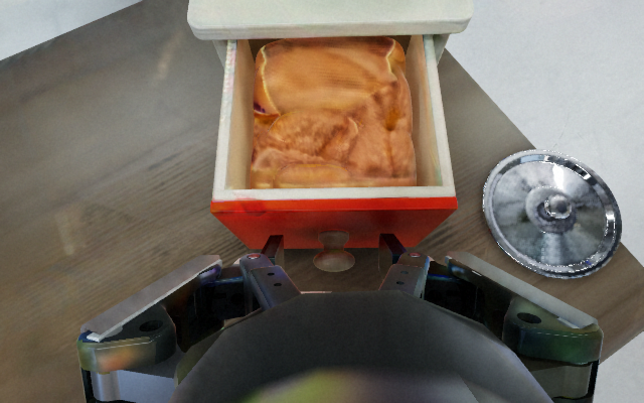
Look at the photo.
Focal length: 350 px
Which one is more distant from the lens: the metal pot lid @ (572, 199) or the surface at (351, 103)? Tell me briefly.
The metal pot lid @ (572, 199), I'd say.
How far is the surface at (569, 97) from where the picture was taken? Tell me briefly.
Approximately 112.5 cm.
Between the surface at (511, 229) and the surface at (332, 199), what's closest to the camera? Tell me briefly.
The surface at (332, 199) is in front.
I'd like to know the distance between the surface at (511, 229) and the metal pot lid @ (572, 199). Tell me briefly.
Close to 5.1 cm.
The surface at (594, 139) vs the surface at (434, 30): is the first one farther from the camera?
yes
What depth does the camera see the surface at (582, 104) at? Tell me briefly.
About 111.6 cm.
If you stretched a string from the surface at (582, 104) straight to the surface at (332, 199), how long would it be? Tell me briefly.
About 130.0 cm, straight-line.
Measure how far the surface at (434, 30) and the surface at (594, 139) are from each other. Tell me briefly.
Just about 118.8 cm.
